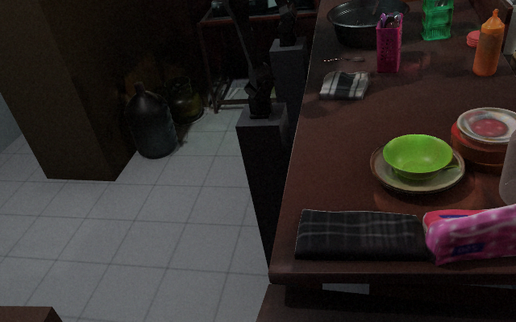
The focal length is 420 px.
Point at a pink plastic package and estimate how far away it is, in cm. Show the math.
Position in the image: (468, 233)
Edge pixels: (468, 210), (472, 259)
Size in the image = √((472 - 468)² + (259 - 210)²) = 49 px
Physical size ≈ 9.3 cm
Depth = focal length × physical size / size in the image = 420 × 9.3 / 49 = 79.7 cm
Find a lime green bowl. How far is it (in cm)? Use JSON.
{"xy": [421, 157], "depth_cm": 101.7}
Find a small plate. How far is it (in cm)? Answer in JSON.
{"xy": [495, 123], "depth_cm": 99.3}
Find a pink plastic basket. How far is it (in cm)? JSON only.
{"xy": [393, 64], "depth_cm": 141.9}
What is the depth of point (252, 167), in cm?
142.0
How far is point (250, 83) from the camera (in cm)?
133.8
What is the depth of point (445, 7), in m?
1.523
